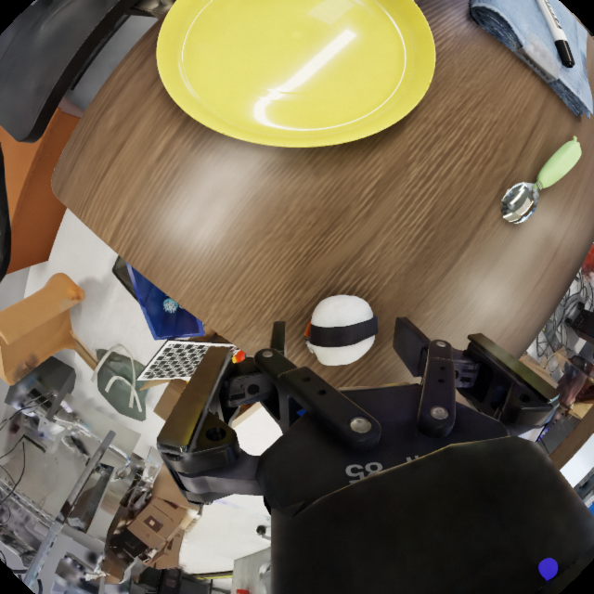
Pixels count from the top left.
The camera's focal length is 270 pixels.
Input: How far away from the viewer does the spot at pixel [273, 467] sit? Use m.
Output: 0.063 m
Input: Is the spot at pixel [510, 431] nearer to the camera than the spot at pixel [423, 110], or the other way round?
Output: the spot at pixel [510, 431]
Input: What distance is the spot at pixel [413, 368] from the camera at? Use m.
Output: 0.136 m
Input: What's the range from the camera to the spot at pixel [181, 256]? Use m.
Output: 0.173 m
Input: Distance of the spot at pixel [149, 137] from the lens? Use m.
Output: 0.146 m
